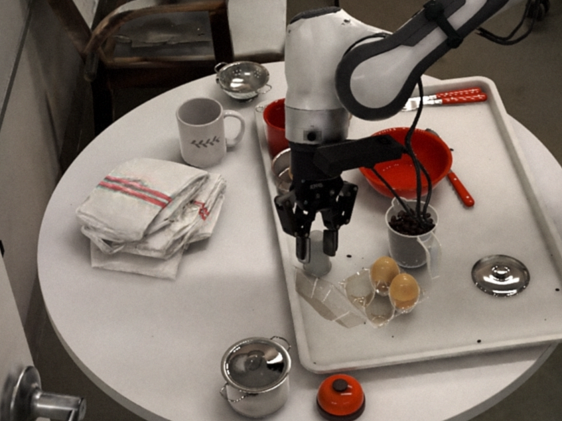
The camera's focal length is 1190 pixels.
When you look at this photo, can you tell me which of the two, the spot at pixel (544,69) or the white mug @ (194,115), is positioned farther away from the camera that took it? spot at pixel (544,69)
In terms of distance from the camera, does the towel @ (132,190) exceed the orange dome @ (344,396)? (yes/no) yes
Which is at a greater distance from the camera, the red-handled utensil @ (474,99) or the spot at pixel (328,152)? red-handled utensil @ (474,99)
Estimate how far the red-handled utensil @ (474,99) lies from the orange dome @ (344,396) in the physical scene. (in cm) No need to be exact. 75
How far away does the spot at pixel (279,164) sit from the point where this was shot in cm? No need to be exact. 206
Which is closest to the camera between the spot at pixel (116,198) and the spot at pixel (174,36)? spot at pixel (116,198)
